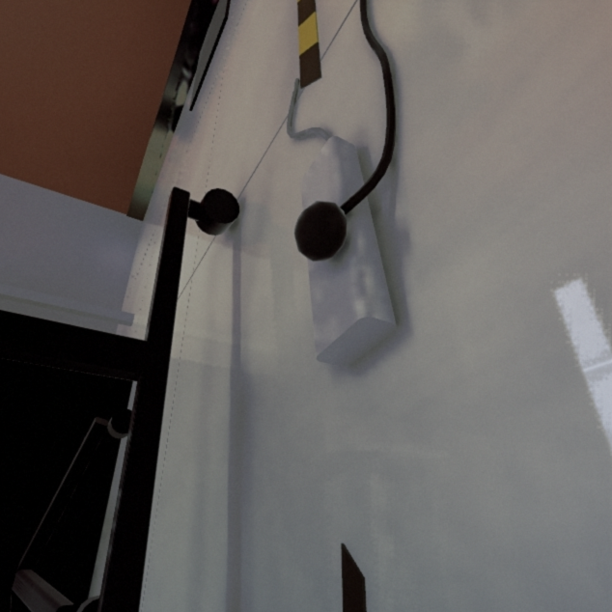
Hey, which is nearer the camera, the white power strip @ (341, 313) or the spot at (87, 424)?
(1) the white power strip @ (341, 313)
(2) the spot at (87, 424)
(1)
Give the depth of the whiteboard stand @ (143, 456) relative to the camera.
(1) 906 millimeters
(2) 584 millimeters
(3) 376 millimeters
(4) 1406 millimeters
(3)
Could you check which is nearer to the camera, the spot at (372, 502) or the spot at (579, 344)?
(1) the spot at (372, 502)
(2) the spot at (579, 344)
(2)
Estimate depth: the spot at (514, 277).
(1) 95 millimeters
(2) 182 millimeters
(3) 49 millimeters
(2)
What distance separates the whiteboard stand @ (143, 456) from the white power strip @ (341, 313)?
(1) 470 millimeters
(2) 900 millimeters
(3) 1721 millimeters
(4) 246 millimeters
(4)
i need the depth for the spot at (69, 423)
(1) 1103 millimeters
(2) 1715 millimeters
(1)
